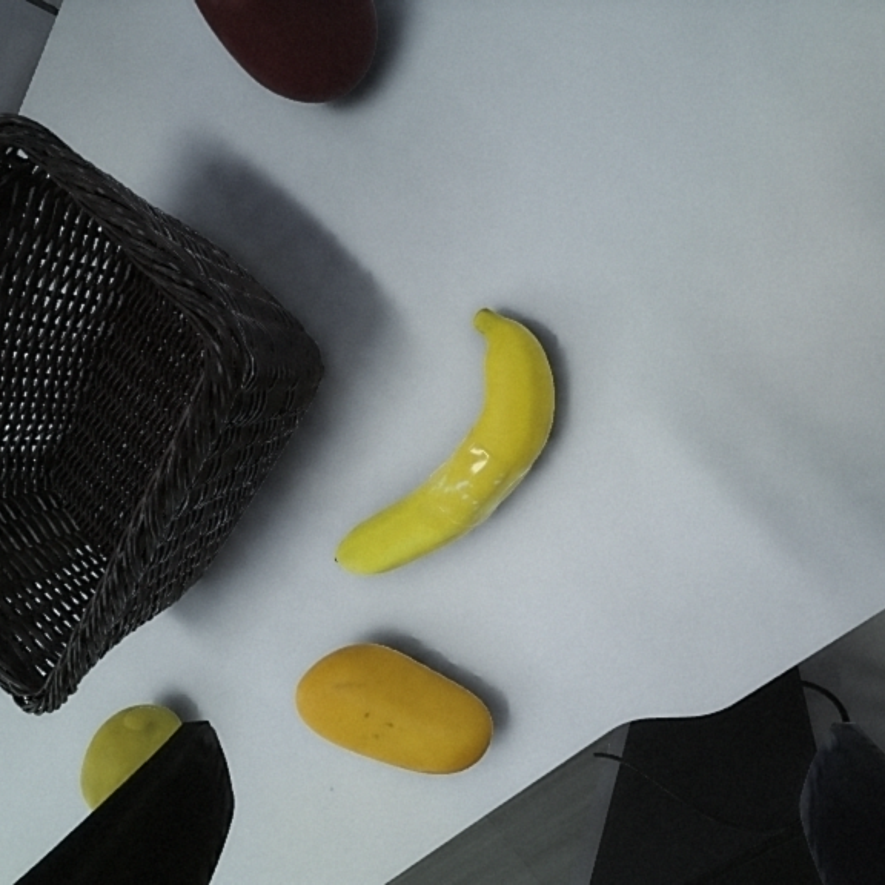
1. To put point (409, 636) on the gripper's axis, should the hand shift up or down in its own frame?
down
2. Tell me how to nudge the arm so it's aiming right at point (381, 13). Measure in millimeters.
left by 73 / up by 183
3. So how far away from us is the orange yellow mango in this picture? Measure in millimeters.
316
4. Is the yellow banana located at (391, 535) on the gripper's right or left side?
left
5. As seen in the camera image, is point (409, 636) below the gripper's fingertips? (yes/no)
no
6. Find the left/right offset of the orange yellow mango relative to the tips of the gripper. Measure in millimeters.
left by 76
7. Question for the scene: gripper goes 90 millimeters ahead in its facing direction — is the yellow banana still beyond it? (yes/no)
yes
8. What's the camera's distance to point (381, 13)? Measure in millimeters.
291
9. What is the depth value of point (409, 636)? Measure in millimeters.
349
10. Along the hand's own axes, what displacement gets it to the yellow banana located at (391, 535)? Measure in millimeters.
left by 71 / down by 73 / forward by 190
